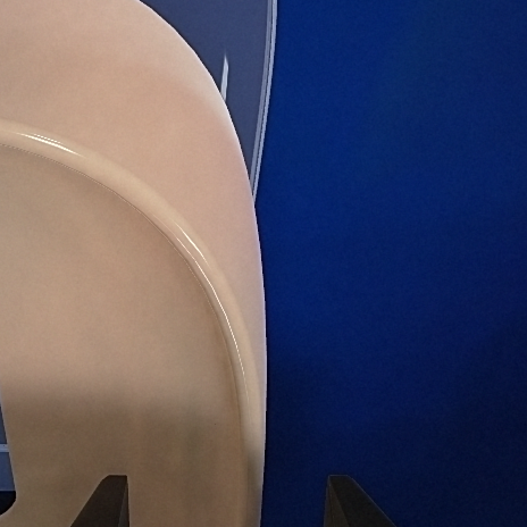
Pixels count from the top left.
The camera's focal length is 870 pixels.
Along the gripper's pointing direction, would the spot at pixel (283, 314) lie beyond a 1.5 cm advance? Yes.
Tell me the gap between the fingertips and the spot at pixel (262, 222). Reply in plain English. Roughly 4.6 cm.
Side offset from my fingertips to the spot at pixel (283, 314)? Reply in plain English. Just about 1.1 cm to the right.
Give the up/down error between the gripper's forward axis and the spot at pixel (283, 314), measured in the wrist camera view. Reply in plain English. It's 0.7 cm up.
